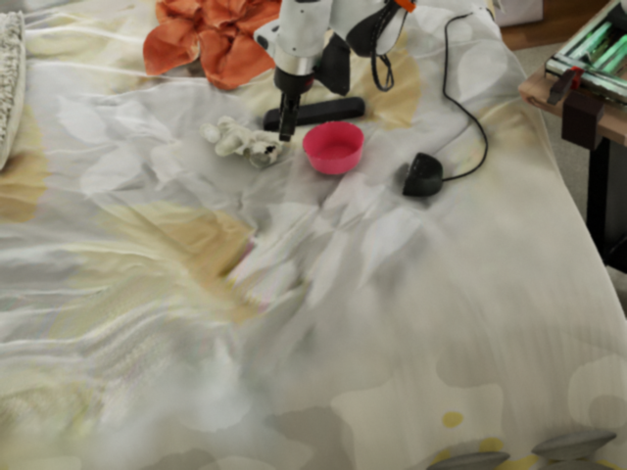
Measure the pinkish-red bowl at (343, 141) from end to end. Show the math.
True size ≈ 11.9 cm
Edge pixels: (302, 147), (362, 147)
Size in the image = 362 − 302 = 60 px
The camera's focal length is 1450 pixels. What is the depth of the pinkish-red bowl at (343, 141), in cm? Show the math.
Distance from the camera = focal length × true size ÷ size in the image = 1450 × 11.9 ÷ 60 = 287.6 cm
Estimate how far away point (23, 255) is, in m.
2.747
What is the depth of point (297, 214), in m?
2.717
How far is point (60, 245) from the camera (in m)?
2.750
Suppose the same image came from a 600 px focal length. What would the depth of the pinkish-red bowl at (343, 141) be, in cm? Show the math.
Distance from the camera = focal length × true size ÷ size in the image = 600 × 11.9 ÷ 60 = 119.0 cm
